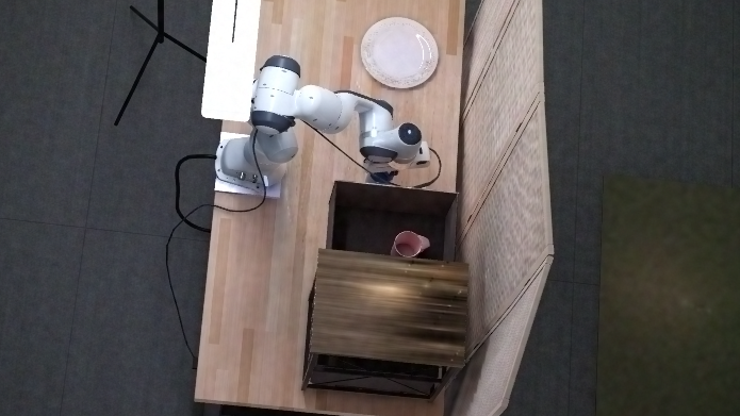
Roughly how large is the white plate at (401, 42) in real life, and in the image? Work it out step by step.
True size ≈ 25.6 cm
Opposite edges: (360, 52), (438, 52)
Size in pixels = 438 - 360 = 78 px
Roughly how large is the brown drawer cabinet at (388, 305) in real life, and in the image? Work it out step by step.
True size ≈ 65.4 cm
Opposite edges: (379, 395), (400, 186)
Size in pixels = √((400 - 379)² + (395 - 186)²) = 210 px
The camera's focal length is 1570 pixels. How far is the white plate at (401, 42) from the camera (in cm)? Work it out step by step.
Distance from the camera = focal length · true size / size in pixels = 1570 · 25.6 / 78 = 515.3 cm
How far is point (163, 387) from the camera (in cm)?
553.0
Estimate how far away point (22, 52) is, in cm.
584.0
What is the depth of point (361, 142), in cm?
453.4
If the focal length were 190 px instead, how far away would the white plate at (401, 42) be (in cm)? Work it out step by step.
Distance from the camera = focal length · true size / size in pixels = 190 · 25.6 / 78 = 62.4 cm
